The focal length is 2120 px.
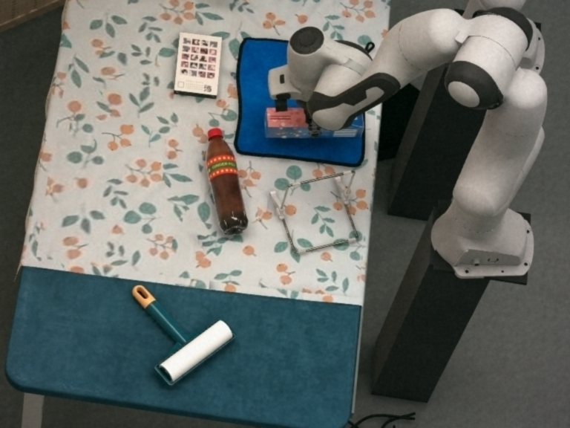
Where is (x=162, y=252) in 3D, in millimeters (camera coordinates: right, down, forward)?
(-258, 80, 4447)

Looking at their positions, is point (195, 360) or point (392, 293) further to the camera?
point (392, 293)

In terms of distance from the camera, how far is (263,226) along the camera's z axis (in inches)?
177.56

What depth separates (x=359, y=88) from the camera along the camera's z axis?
414.6 cm

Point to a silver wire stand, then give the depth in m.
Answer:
(346, 198), 4.545 m

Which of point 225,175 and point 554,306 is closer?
point 225,175

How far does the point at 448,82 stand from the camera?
3.96 metres

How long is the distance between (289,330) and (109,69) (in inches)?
28.36

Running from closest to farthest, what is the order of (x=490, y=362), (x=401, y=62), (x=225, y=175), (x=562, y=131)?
(x=401, y=62), (x=225, y=175), (x=490, y=362), (x=562, y=131)

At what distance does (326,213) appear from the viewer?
454.6 centimetres

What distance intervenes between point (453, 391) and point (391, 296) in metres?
0.29

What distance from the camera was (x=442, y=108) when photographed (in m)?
4.92

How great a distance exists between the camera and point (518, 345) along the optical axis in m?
5.27

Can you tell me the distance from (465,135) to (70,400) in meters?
1.13

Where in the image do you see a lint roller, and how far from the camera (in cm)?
[192, 354], 429.8 cm

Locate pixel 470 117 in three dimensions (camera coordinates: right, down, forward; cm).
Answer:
(43.2, -22.4, 494.2)

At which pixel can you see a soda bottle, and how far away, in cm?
(227, 216), 444.0 cm

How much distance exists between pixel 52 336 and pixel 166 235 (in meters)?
0.34

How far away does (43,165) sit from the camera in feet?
14.78

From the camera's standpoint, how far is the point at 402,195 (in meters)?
5.30
